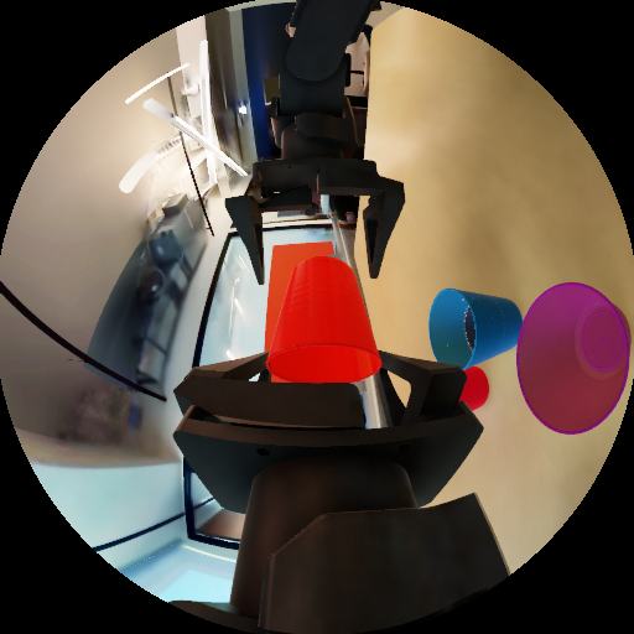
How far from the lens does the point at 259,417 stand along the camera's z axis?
2.49 inches

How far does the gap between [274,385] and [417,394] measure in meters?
0.063

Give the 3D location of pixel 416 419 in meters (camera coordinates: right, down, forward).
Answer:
(0.046, 0.047, 0.088)

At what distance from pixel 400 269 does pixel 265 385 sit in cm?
46.0

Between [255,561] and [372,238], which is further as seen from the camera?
[372,238]

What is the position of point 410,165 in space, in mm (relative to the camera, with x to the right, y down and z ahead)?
(179, -290, 330)

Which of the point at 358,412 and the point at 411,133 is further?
the point at 411,133

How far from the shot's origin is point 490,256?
0.190m

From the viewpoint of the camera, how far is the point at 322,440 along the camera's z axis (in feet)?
0.176

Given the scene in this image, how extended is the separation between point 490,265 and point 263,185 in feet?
0.841

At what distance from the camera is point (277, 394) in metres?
0.073

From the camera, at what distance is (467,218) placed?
21.9 cm

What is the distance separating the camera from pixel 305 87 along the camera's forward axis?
4.63 inches

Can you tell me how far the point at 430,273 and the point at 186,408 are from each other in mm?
377

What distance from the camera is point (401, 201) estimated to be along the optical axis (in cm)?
15.4

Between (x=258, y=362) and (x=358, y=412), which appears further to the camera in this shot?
(x=258, y=362)

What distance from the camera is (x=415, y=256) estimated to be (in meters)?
0.386
